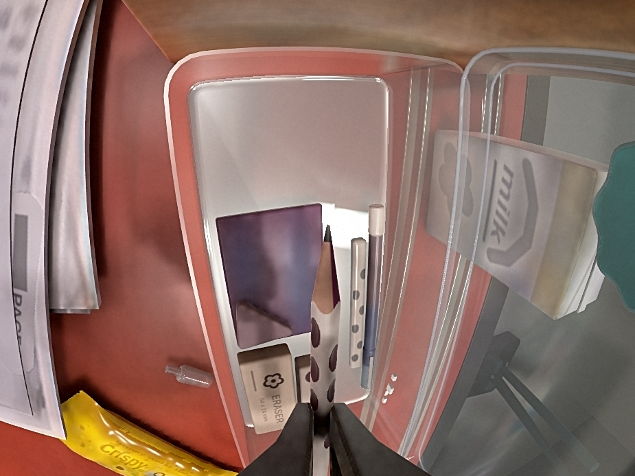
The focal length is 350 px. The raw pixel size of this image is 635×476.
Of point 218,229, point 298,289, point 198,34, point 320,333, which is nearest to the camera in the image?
point 198,34

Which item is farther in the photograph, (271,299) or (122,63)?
(271,299)

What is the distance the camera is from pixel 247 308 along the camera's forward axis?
13.3cm

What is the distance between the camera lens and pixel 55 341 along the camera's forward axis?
120mm

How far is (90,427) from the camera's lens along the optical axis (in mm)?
128

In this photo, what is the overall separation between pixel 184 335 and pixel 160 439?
0.239 feet

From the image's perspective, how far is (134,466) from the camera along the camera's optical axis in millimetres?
143

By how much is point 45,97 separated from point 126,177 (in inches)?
1.73

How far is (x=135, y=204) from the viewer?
11.5 cm

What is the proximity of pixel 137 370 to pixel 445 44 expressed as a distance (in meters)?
0.174

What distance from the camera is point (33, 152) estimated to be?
0.076m

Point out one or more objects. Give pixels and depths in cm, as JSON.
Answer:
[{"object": "polka dot stick", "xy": [357, 261], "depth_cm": 14.5}, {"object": "yellow snack packet", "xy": [160, 460], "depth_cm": 14.7}, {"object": "beige eraser block", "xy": [275, 369], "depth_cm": 14.6}, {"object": "white spotted pencil", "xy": [327, 327], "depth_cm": 8.5}]

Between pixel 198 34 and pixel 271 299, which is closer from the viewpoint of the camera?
pixel 198 34

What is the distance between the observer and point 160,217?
0.393 feet

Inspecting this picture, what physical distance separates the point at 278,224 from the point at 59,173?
8.1 centimetres

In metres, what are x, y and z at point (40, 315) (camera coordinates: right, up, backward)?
(-0.100, -0.026, -0.094)

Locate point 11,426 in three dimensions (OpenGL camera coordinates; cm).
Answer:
(-18.0, -10.7, -12.3)

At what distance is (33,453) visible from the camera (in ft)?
0.438
